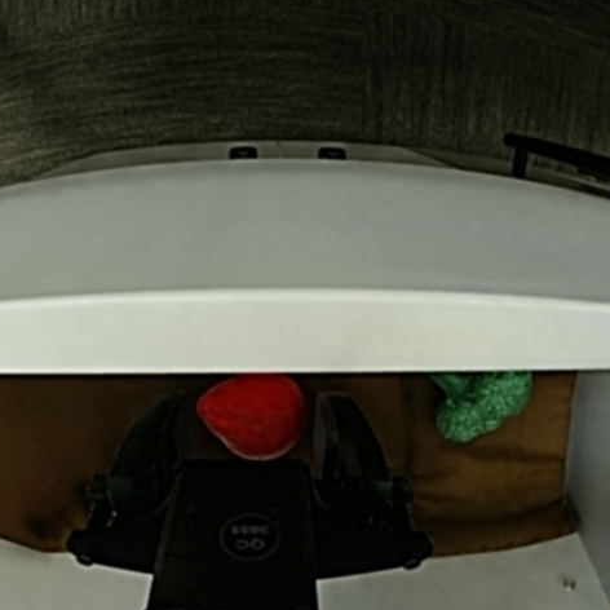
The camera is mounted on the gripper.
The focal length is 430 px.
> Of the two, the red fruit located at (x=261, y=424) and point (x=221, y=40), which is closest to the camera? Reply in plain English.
Comparing the red fruit located at (x=261, y=424) with point (x=221, y=40), the nearer to the camera is the red fruit located at (x=261, y=424).
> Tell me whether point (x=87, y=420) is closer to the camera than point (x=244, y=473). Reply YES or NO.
NO.
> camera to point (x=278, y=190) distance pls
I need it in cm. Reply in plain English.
Point (x=278, y=190) is at a depth of 10.5 cm.
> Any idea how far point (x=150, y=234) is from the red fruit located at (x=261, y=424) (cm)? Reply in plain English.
The distance of point (x=150, y=234) from the red fruit located at (x=261, y=424) is about 8.7 cm.
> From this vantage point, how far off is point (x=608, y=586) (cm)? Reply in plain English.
Along the camera's viewing axis, point (x=608, y=586) is 14.2 cm out.
